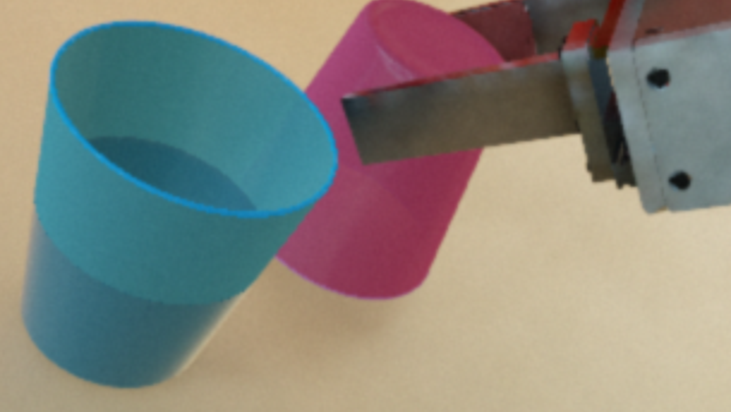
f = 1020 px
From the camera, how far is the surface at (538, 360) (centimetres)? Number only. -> 38.3
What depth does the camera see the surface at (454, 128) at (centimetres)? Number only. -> 29.8
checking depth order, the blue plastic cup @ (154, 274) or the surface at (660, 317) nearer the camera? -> blue plastic cup @ (154, 274)
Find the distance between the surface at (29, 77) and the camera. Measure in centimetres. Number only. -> 37.7
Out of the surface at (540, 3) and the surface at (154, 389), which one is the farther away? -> surface at (540, 3)
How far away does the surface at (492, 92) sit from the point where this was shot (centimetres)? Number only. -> 28.8
